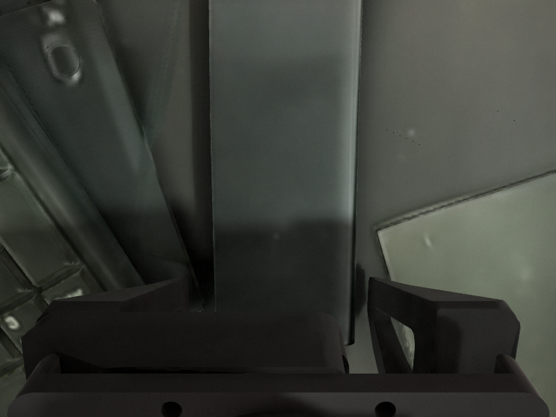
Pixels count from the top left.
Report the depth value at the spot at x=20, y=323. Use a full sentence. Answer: Looking through the camera, the spot at x=20, y=323 is about 195 mm away.
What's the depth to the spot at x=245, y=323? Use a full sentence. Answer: The distance from the camera to the spot at x=245, y=323 comes out to 127 mm.
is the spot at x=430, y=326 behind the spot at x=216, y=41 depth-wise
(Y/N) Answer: N
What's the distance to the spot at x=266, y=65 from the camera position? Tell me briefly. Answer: The scene depth at the spot at x=266, y=65 is 185 mm.
